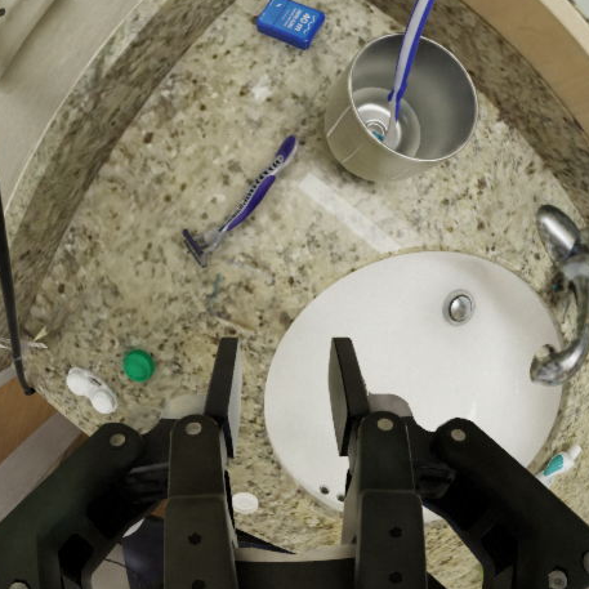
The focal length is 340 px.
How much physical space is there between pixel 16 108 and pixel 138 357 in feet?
0.766

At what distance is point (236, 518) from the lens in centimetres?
34.8

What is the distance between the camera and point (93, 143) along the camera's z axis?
221 millimetres

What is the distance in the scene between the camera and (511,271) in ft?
0.964

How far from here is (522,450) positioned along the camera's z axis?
40.8 centimetres

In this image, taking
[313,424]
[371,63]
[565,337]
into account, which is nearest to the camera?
[371,63]

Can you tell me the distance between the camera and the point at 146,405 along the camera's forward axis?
30.9 centimetres

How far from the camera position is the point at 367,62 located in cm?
18.1

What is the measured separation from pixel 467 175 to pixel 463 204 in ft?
0.088

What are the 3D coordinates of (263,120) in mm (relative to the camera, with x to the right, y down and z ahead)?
(-24, -144, 254)

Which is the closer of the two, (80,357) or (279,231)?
(279,231)

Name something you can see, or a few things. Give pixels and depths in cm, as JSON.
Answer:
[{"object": "toothbrush", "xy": [395, 98], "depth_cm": 18.1}, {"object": "metal tap", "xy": [548, 369], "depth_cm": 23.9}, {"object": "blue floss box", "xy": [300, 30], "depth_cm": 22.1}]

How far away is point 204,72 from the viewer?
242 millimetres

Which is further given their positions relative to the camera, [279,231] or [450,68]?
[279,231]

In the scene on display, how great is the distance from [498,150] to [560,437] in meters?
0.386

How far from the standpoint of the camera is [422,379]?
1.534 feet

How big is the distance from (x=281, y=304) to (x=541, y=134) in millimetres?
293

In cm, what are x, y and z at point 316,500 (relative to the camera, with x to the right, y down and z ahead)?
(2.9, 24.8, 35.6)
